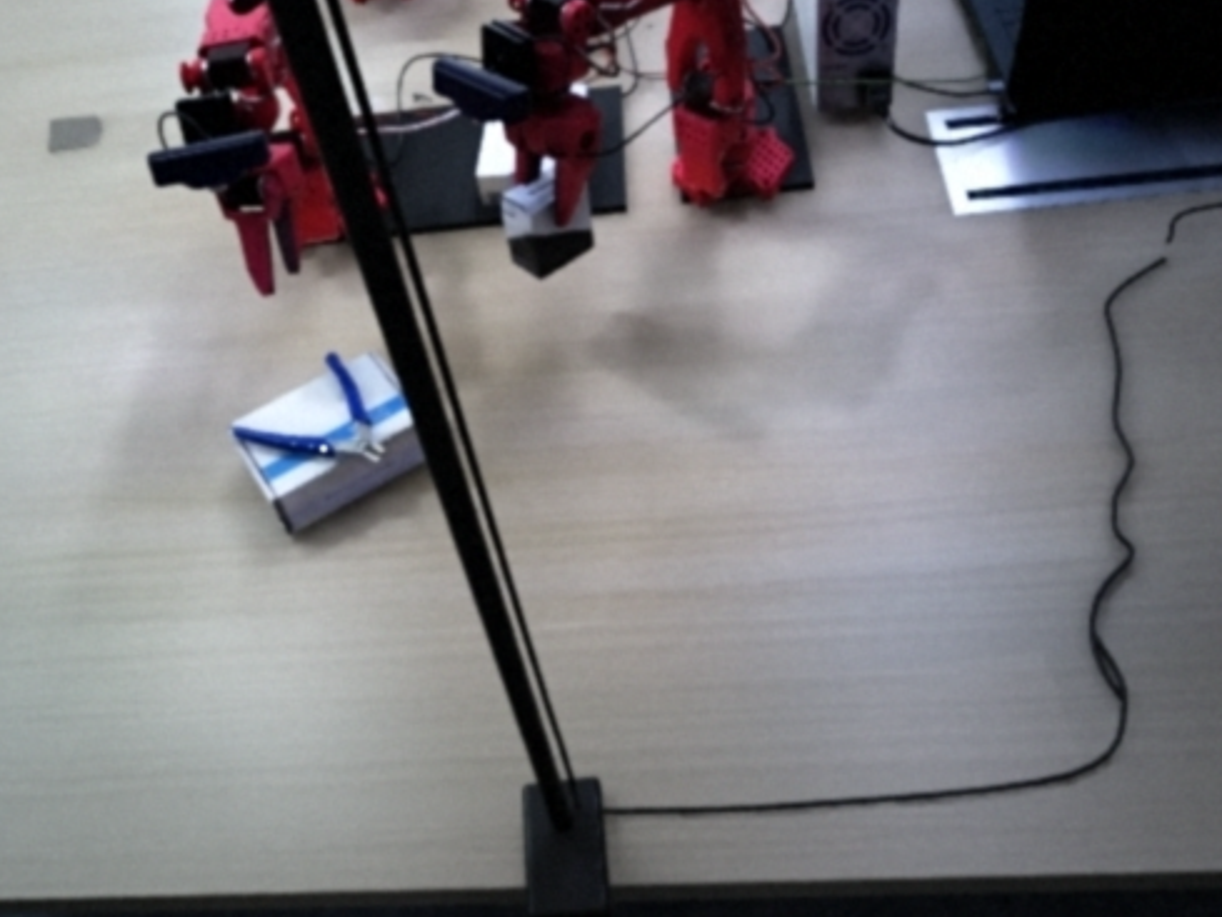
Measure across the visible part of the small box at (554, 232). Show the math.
Real span: about 7.0 cm
Edge pixels: (527, 184), (571, 261)
Span in pixels = sqrt((571 - 527)^2 + (261 - 184)^2) = 89 px
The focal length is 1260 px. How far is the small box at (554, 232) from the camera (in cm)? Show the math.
Distance = focal length * real span / span in pixels = 1260 * 7.0 / 89 = 99.1 cm
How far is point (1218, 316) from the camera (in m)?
0.978
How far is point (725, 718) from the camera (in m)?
0.824
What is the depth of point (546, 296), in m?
1.096
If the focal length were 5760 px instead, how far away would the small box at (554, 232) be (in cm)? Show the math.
Distance = focal length * real span / span in pixels = 5760 * 7.0 / 89 = 453.0 cm
